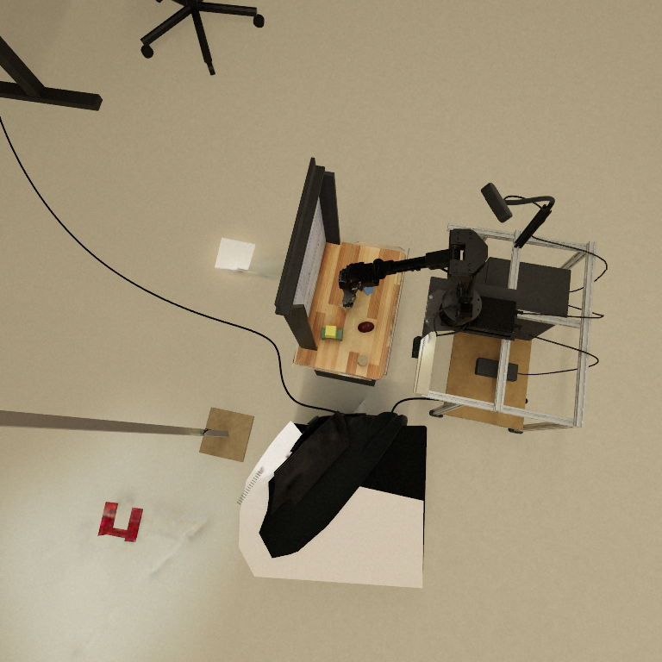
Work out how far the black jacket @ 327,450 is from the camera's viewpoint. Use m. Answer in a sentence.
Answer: As far as I can tell, the black jacket @ 327,450 is 1.18 m from the camera.
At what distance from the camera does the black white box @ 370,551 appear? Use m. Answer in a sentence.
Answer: The distance between the camera and the black white box @ 370,551 comes out to 1.15 m.
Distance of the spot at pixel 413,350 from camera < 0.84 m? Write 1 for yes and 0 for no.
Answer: 0
